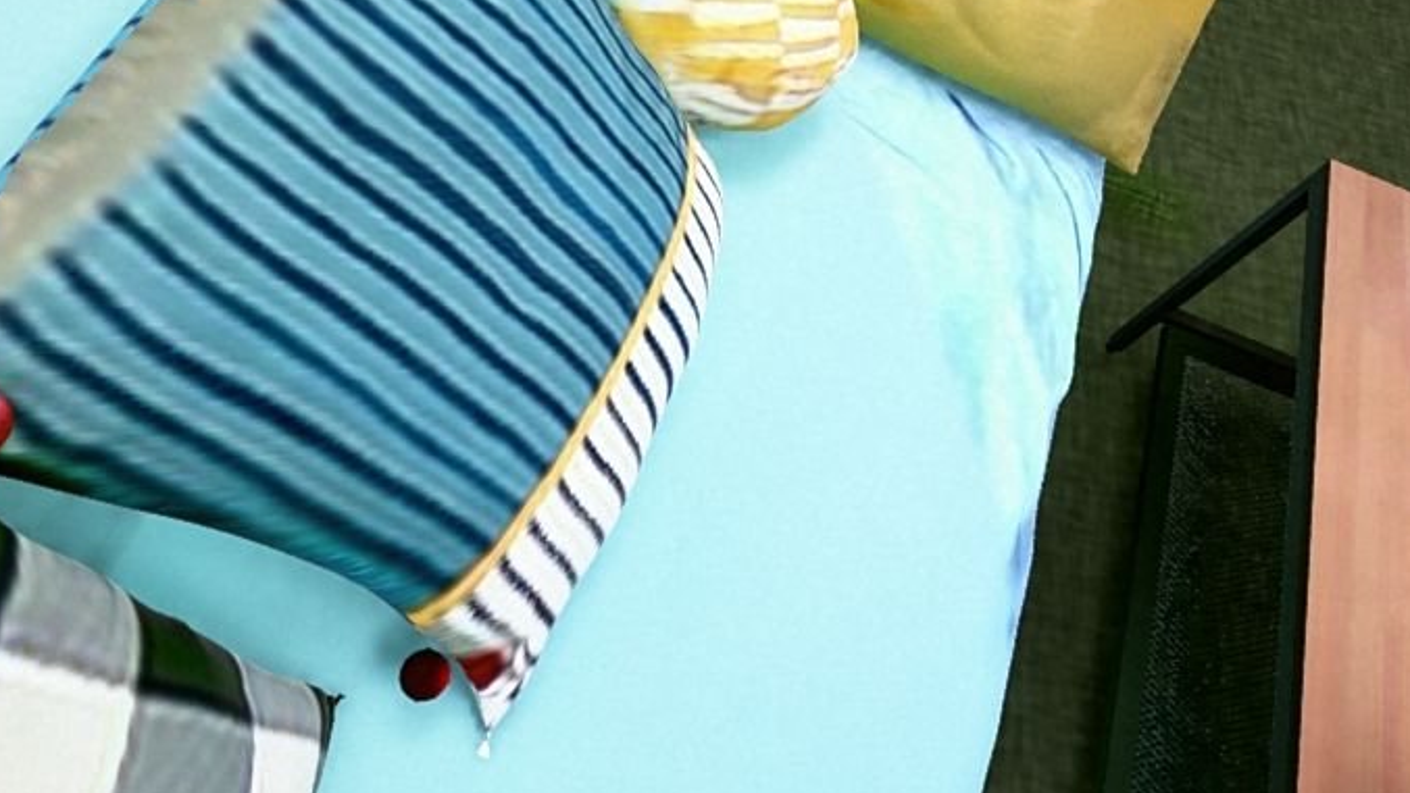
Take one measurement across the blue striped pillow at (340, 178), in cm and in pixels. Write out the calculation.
Actual size ~ 38.4 cm
Edges: (106, 46), (682, 372)
Apparent size = sqrt((682 - 106)**2 + (372 - 46)**2) = 662 px
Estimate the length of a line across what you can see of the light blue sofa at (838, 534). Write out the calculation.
Actual size ~ 28.3 cm
Edges: (701, 481), (1020, 605)
Apparent size = sqrt((1020 - 701)**2 + (605 - 481)**2) = 342 px
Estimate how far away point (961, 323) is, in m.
0.939
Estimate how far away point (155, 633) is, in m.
0.517
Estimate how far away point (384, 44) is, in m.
0.551
